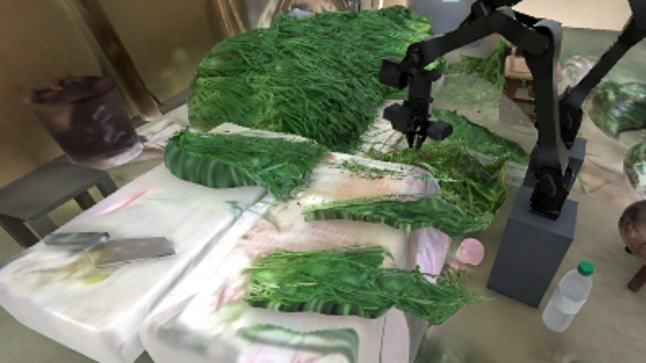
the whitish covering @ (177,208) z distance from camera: 84.4cm
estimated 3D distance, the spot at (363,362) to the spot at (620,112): 163.1cm
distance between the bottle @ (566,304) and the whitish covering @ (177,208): 92.0cm
